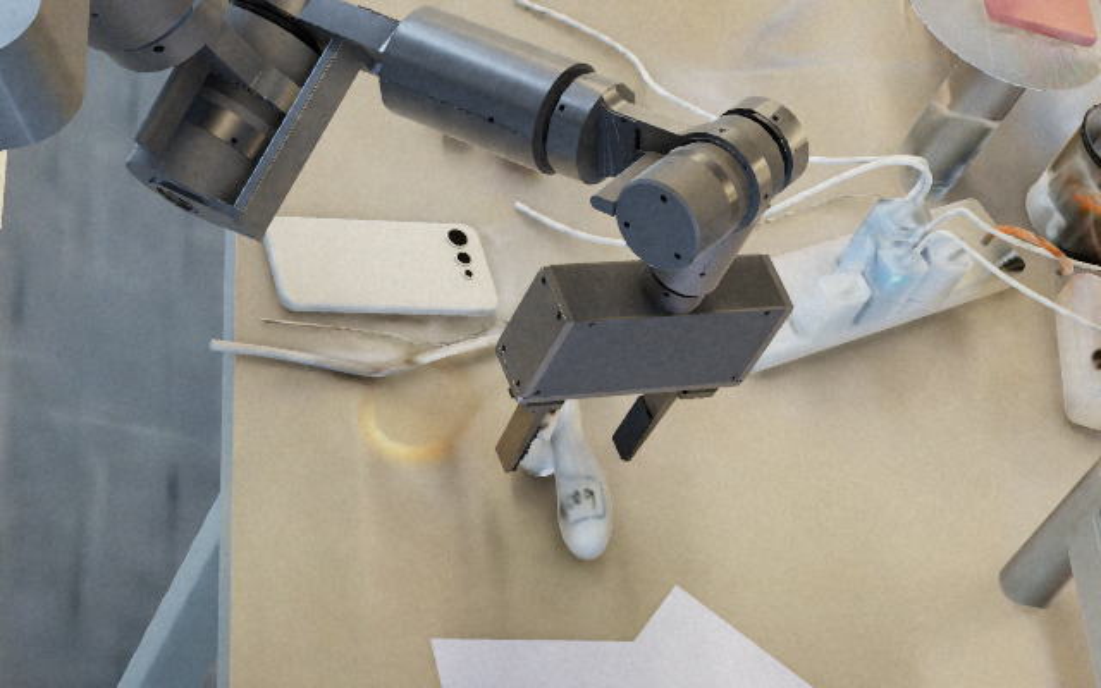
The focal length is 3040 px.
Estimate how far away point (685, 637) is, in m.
1.976
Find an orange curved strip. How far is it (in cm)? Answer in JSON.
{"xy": [1017, 233], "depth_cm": 219.4}
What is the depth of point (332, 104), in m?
1.855
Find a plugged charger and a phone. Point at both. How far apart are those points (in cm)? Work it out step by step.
Plugged charger: at (890, 276), depth ~ 213.8 cm
Phone: at (344, 282), depth ~ 203.9 cm
Offset in the image plane ~ 37.6 cm
Depth offset = 213.8 - 203.9 = 9.9 cm
Straight-line distance = sqrt(offset in the image plane**2 + depth offset**2) = sqrt(37.6**2 + 9.9**2) = 38.9 cm
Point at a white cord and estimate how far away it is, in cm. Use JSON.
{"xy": [296, 355], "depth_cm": 198.8}
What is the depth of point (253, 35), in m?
1.837
